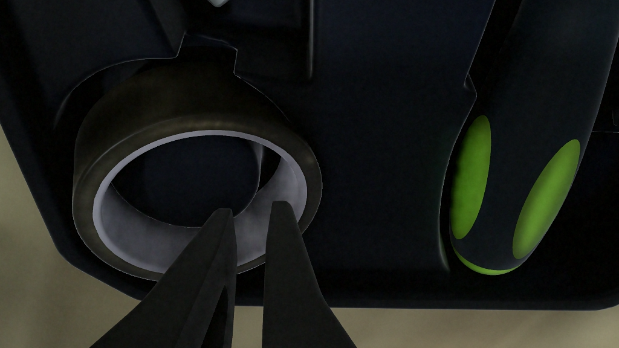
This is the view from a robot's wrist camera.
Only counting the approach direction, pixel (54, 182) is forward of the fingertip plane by 0.8 cm.
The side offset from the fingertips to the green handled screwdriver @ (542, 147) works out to 5.6 cm to the right.
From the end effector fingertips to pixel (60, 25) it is 5.1 cm.
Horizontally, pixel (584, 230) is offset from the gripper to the right.
